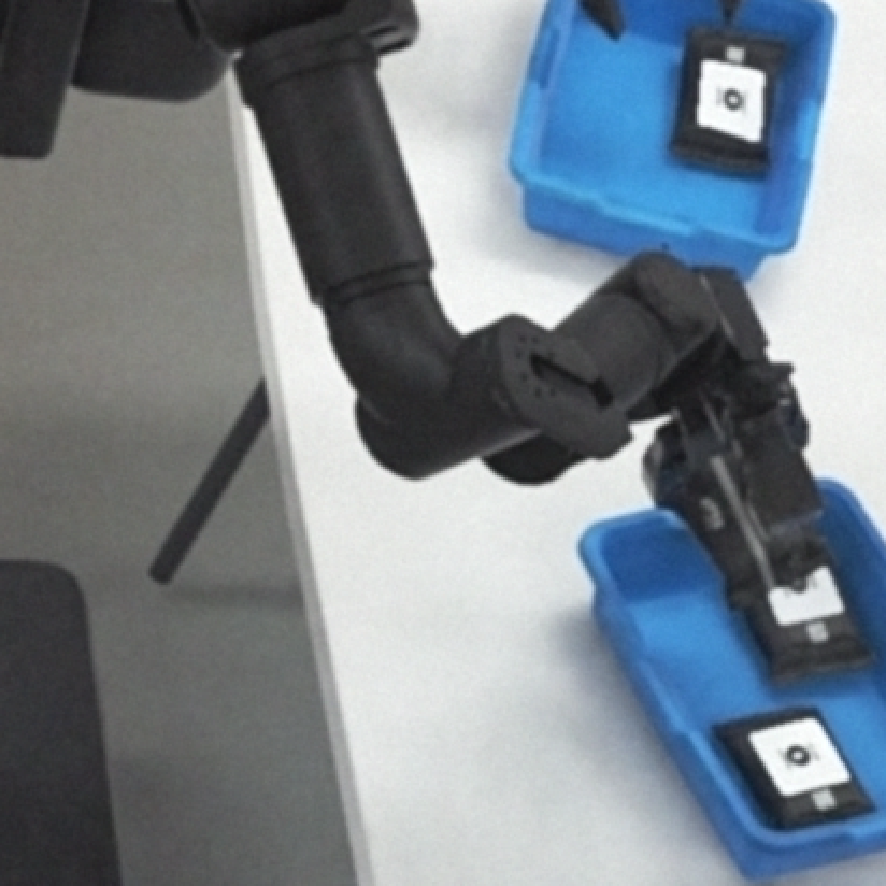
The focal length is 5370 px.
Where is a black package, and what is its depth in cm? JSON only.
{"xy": [742, 121], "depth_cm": 442.3}
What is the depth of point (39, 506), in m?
5.03
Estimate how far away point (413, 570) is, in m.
4.03
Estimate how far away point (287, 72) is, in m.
3.42
